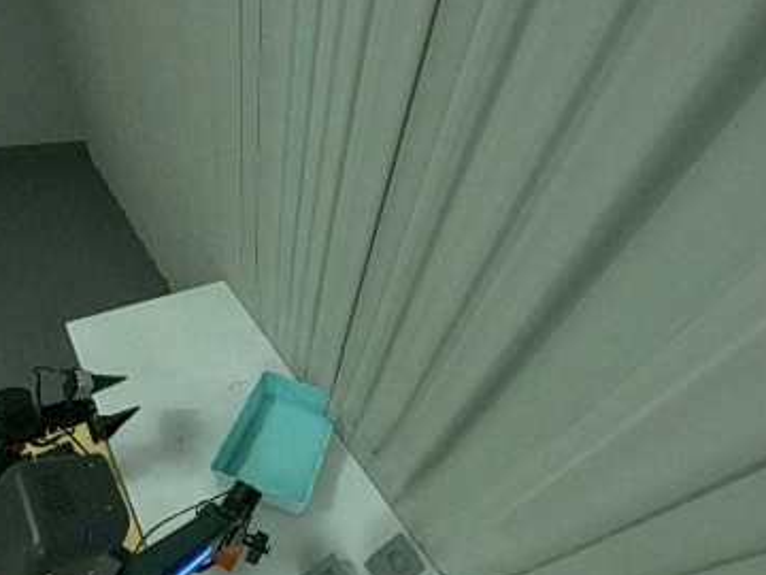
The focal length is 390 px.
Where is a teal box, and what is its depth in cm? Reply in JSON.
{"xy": [260, 439], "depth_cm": 108.1}
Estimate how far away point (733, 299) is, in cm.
35.4
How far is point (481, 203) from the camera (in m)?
0.52
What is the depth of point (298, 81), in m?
0.75
